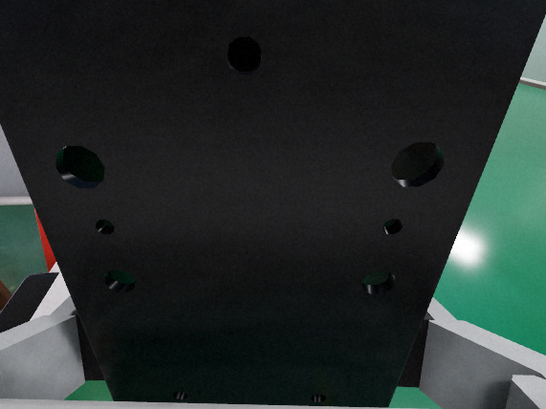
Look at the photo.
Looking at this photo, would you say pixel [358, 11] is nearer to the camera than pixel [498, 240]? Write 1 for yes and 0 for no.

1

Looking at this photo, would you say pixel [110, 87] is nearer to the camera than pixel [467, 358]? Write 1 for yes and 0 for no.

1

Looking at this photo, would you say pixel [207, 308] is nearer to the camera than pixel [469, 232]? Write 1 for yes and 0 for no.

1

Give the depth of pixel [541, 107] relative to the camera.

40 inches

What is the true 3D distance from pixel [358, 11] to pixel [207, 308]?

2 inches

